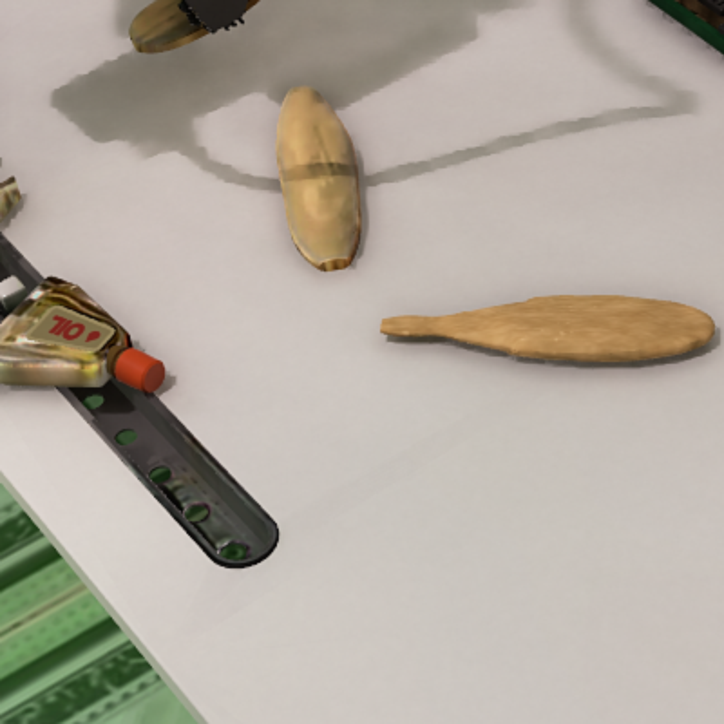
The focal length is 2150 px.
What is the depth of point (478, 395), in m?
0.68
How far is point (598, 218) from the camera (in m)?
0.74
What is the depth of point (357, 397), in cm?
68.7
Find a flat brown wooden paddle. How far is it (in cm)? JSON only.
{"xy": [572, 315], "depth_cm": 69.5}
